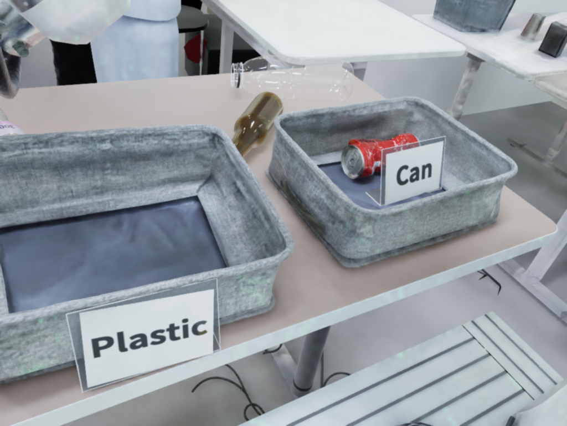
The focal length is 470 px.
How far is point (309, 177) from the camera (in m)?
0.568
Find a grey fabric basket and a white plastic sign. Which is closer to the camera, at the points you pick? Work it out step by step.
Grey fabric basket: at (368, 233), depth: about 53.3 cm
White plastic sign: at (133, 326), depth: about 38.7 cm
Depths: 38.7 < 53.3
Closer to the camera: white plastic sign
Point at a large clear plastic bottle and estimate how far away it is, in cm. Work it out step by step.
Location: (299, 71)
Edge pixels: (230, 74), (353, 82)
Size in pixels = sqrt((353 - 230)^2 + (82 - 74)^2) = 123 px
True size: about 22.4 cm
Depth = focal length * true size / size in pixels = 470 * 22.4 / 123 = 85.6 cm
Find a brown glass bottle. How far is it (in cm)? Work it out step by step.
Location: (259, 124)
Edge pixels: (243, 112), (269, 134)
Size in pixels = sqrt((269 - 243)^2 + (134 - 112)^2) = 34 px
True size: about 5.2 cm
Depth = focal length * true size / size in pixels = 470 * 5.2 / 34 = 71.9 cm
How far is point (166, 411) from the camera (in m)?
1.265
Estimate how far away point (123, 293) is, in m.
0.368
